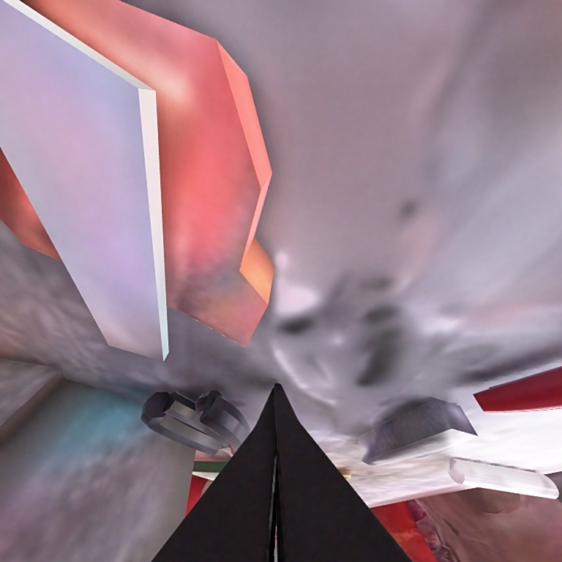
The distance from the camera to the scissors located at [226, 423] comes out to 4 in.
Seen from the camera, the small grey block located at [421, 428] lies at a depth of 4 in.
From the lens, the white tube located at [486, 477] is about 6 in away.
